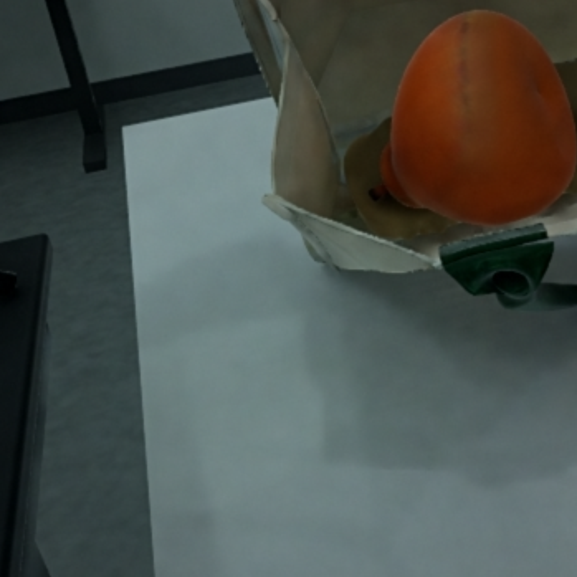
does the orange @ (480, 146) exceed 50 cm in distance from the camera Answer: no
How far away from the viewer does the point at (116, 321) sit, in centimeters? Answer: 205.7
In this picture, how far from the camera is the point at (98, 524), in centimeters? Answer: 146.7
Is the point at (427, 9) or the point at (481, 219) the nearer one? Answer: point at (481, 219)
I want to know how far the point at (372, 219) is from the camera. I need it in centimeters. Answer: 42.5
What's the z-distance of the point at (438, 177) from the camera, in centimeters? Answer: 35.0
what depth is the point at (422, 85) at
I need it in centimeters. Answer: 34.3
